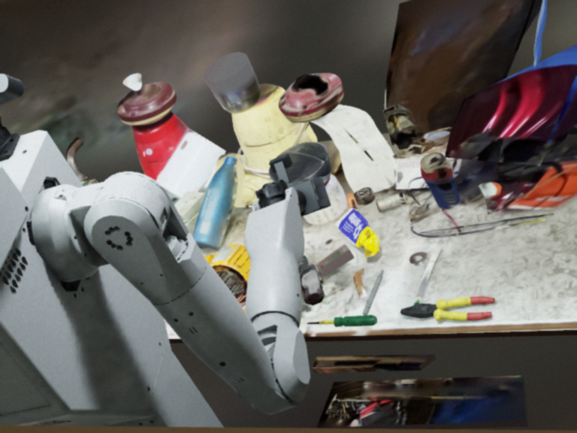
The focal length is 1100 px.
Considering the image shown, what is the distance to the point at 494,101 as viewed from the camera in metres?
2.618

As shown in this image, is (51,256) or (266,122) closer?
(51,256)

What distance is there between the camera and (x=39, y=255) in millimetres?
1705

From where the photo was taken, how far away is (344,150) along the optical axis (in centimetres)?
276.2

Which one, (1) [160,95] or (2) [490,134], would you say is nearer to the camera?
(2) [490,134]

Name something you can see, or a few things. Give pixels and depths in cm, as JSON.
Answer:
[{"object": "long flat silver strip", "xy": [427, 272], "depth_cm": 248.6}, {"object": "green handled screwdriver", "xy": [346, 322], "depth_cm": 246.0}, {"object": "maroon rounded disc", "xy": [319, 101], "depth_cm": 264.7}, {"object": "yellow handled pliers", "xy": [439, 306], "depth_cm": 238.0}, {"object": "red glossy cover", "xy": [538, 113], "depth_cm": 255.3}, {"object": "blue plastic bottle", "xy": [227, 186], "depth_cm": 288.3}]

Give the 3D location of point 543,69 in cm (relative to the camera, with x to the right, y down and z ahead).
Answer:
(59.2, -34.1, 255.6)

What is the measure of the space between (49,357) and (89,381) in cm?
11.1

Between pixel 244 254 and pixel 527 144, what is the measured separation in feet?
2.320

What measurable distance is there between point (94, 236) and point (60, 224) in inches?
2.23

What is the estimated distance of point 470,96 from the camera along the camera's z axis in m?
2.636

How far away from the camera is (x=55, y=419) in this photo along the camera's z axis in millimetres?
1721

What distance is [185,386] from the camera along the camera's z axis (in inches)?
81.27

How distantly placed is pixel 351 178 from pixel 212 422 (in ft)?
2.950

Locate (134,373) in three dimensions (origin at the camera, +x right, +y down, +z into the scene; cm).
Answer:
(-26.6, 27.0, 189.6)

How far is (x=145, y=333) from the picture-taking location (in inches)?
77.44

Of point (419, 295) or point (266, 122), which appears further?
point (266, 122)

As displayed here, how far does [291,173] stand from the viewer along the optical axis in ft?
9.111
